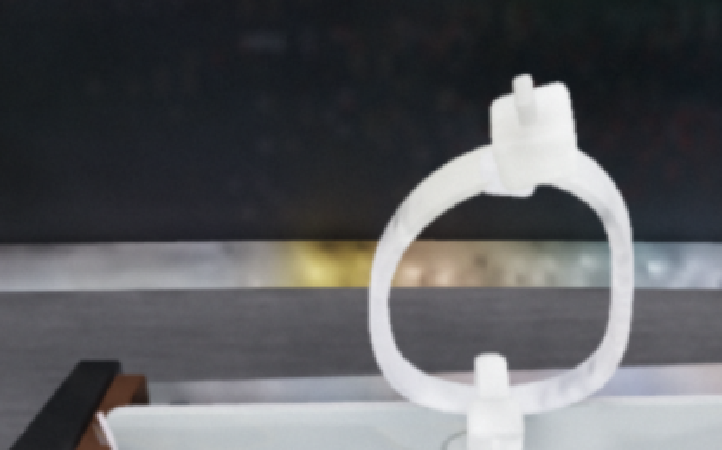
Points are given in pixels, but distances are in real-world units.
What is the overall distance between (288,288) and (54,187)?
0.245 ft

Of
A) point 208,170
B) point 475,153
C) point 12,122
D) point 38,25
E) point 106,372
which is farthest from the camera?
point 208,170

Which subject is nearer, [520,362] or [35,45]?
[35,45]

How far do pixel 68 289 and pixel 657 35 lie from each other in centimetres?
18.9

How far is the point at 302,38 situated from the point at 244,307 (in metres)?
0.118

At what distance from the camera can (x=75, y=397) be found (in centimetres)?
10.3

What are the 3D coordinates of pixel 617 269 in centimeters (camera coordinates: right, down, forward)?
(1.7, 0.3, 6.5)

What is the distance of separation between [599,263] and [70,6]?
0.590 feet

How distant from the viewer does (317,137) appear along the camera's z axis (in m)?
0.251

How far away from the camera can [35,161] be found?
263 millimetres

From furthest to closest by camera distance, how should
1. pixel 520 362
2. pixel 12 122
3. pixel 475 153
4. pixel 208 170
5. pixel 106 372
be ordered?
pixel 520 362 > pixel 208 170 > pixel 12 122 > pixel 106 372 > pixel 475 153

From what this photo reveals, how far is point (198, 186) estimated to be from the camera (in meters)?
0.277

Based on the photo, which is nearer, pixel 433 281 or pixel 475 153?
pixel 475 153

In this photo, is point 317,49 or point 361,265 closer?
point 317,49

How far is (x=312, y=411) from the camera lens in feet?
0.303

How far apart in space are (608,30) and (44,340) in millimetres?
189

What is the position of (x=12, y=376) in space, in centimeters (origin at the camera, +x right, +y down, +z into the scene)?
(-10.1, 4.4, 29.9)

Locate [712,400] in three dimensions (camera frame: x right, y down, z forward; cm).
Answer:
(3.1, 1.6, 8.9)

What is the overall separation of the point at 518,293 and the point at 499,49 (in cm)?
11.3

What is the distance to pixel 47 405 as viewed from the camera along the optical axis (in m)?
0.102

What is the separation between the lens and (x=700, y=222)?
298 millimetres

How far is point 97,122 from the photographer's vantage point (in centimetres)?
24.3

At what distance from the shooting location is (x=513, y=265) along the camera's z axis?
0.310 metres
